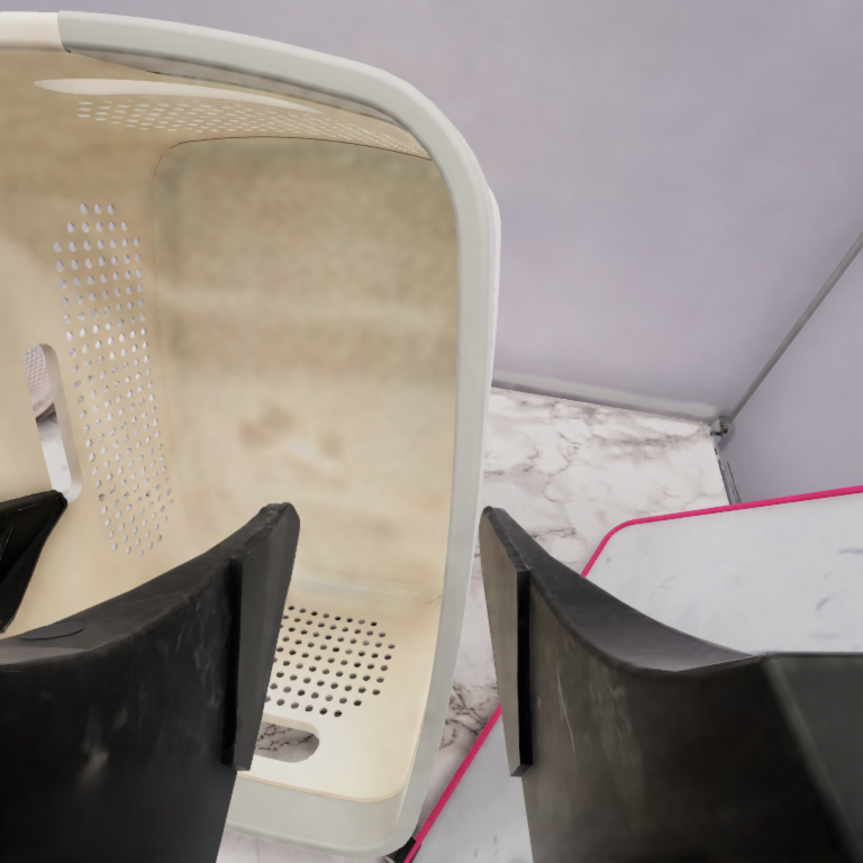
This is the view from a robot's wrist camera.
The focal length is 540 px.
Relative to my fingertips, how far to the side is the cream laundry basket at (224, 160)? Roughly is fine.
left by 12 cm
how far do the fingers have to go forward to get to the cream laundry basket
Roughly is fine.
29 cm
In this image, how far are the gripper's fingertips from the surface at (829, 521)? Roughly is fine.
34 cm
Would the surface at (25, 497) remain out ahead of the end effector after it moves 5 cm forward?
yep
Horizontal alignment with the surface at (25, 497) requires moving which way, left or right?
left
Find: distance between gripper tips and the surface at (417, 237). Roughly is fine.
25 cm
